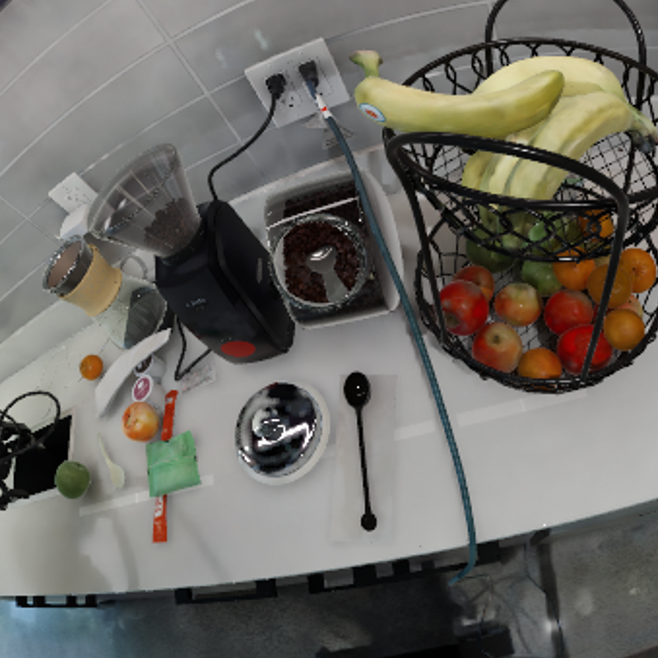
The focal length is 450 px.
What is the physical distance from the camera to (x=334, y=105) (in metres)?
0.63

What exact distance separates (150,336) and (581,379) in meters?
0.70

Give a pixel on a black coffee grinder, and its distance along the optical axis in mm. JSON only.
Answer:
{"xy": [200, 239], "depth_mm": 544}

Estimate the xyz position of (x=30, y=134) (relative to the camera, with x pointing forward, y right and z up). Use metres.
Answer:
(0.568, -0.469, 0.330)

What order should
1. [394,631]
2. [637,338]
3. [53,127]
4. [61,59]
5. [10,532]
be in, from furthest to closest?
[394,631] → [10,532] → [53,127] → [61,59] → [637,338]

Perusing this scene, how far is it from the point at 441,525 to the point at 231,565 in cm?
30.4

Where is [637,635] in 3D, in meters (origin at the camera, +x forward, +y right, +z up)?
(0.844, 0.883, -0.842)

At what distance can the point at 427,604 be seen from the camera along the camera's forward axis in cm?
114.1

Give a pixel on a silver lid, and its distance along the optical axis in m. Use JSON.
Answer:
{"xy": [284, 433], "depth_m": 0.584}

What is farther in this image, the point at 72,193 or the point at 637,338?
the point at 72,193

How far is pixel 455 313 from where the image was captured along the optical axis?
19.97 inches

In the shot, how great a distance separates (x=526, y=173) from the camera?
28.4 cm

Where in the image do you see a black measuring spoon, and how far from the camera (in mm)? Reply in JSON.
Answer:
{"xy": [352, 394], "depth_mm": 604}

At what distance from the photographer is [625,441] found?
1.456ft

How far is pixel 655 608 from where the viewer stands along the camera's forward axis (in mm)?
862

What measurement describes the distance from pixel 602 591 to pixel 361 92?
53.21 inches

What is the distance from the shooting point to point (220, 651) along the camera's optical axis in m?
1.30

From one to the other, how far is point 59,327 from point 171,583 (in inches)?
26.47

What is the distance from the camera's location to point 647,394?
459mm

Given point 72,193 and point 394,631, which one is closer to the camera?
point 72,193
